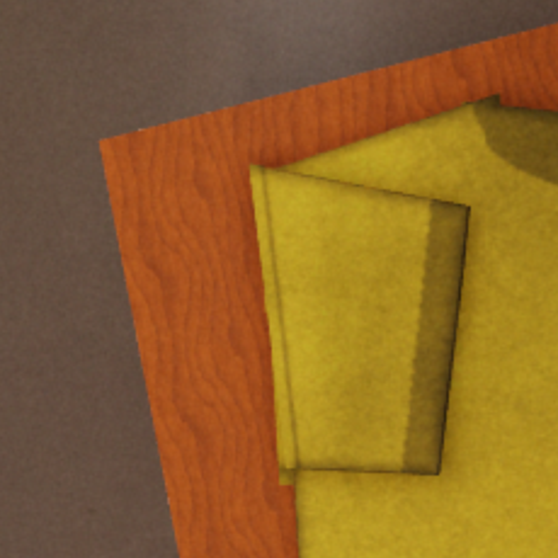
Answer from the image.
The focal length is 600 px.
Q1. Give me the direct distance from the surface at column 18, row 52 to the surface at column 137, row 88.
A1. 8.1 centimeters

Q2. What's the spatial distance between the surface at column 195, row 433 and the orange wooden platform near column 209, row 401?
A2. 1.5 centimeters

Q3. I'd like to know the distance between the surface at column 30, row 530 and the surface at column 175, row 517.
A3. 19.5 centimeters

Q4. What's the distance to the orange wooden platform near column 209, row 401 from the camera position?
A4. 24.3 centimeters

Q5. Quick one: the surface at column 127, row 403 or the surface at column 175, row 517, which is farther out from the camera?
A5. the surface at column 127, row 403

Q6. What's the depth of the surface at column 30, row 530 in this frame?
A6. 38.8 centimeters

